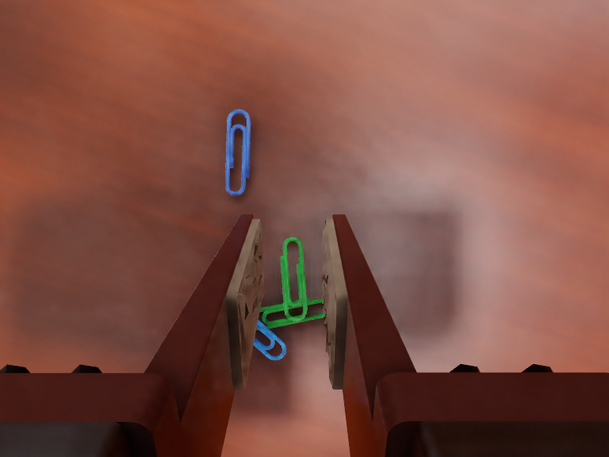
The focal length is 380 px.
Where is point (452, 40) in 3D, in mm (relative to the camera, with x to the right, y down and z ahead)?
(48, -61, 125)

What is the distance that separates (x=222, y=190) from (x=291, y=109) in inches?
1.40

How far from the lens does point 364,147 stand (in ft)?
0.420

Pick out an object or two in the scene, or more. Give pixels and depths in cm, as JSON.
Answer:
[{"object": "green paper clip", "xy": [286, 301], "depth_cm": 12.8}, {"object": "blue paper clip", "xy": [231, 140], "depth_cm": 12.5}]

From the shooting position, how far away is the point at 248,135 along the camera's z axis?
0.410 feet

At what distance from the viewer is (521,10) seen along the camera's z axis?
0.124m

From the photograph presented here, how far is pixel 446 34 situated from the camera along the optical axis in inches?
4.92

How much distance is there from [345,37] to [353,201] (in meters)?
0.053

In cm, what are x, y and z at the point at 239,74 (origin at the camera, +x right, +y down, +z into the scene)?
(-2.1, -5.0, 12.6)

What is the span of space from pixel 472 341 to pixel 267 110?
10.6 centimetres

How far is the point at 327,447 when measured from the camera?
138 millimetres

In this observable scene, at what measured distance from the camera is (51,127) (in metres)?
0.127

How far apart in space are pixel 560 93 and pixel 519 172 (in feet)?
0.094

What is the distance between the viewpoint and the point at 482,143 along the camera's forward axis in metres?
0.128

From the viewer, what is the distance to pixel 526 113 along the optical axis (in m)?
0.127
